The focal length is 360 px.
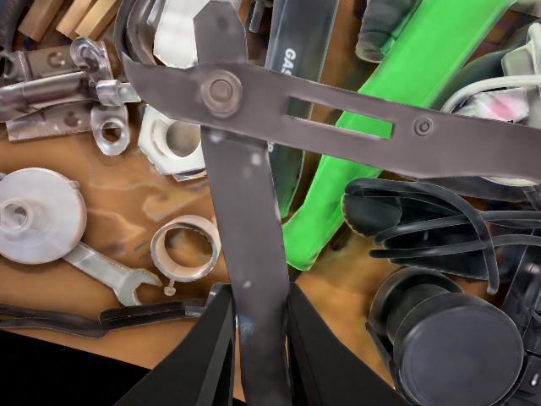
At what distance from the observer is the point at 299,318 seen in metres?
0.082

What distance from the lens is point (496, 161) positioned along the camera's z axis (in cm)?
8.6

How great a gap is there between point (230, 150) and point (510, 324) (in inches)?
5.17

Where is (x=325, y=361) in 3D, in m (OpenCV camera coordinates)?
(0.010, 0.029, 0.065)

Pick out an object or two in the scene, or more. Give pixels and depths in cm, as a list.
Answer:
- collar (193, 222): 16.3 cm
- white round plastic disc (47, 209): 16.1 cm
- dark strap (181, 309): 17.5 cm
- riveted metal strips (232, 127): 8.4 cm
- metal bolt latch (29, 105): 15.7 cm

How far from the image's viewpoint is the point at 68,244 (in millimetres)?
168

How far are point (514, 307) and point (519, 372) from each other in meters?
0.036

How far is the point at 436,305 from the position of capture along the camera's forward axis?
14.4 cm

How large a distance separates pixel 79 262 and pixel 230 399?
0.117 m

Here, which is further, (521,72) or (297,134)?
(521,72)

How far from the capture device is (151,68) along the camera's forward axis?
0.081 m

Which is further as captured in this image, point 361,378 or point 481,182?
point 481,182

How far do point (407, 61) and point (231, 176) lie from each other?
0.096 meters

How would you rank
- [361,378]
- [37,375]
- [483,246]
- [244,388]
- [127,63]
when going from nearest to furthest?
[361,378]
[127,63]
[244,388]
[483,246]
[37,375]

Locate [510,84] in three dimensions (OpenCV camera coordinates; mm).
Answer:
(85, -42, 128)

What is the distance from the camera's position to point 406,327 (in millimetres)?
147

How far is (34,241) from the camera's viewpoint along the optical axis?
161mm

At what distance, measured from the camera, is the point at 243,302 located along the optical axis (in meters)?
0.097
